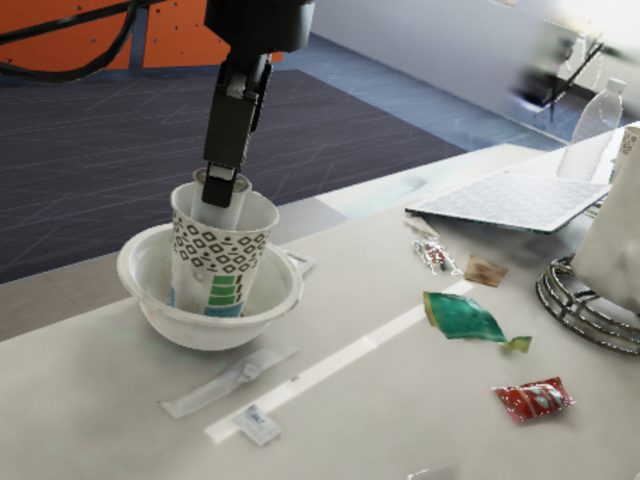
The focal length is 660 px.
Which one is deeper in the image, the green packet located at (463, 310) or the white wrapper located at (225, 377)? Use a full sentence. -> Of the white wrapper located at (225, 377) and the green packet located at (463, 310), the more remote from the camera is the green packet.
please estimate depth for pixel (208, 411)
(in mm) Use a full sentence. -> The range from the camera to pixel (208, 411) is 502 mm.
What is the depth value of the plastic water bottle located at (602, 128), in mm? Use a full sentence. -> Looking through the camera, the plastic water bottle located at (602, 128) is about 1105 mm away.
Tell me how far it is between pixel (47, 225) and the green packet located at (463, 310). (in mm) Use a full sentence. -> Going straight from pixel (47, 225) to the green packet located at (463, 310) covers 1881 mm.
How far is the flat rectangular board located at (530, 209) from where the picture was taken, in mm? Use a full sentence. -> The distance between the lens and the flat rectangular board located at (530, 209) is 885 mm.
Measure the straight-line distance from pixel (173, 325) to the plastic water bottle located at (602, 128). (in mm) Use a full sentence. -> As the crow flies, pixel (173, 325) to the plastic water bottle located at (602, 128) is 867 mm.
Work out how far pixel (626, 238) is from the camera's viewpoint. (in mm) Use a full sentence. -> From the lens, pixel (626, 238) is about 700 mm away.
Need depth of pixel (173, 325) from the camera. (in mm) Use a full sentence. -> Along the camera's viewing axis, pixel (173, 325) is 525 mm out.
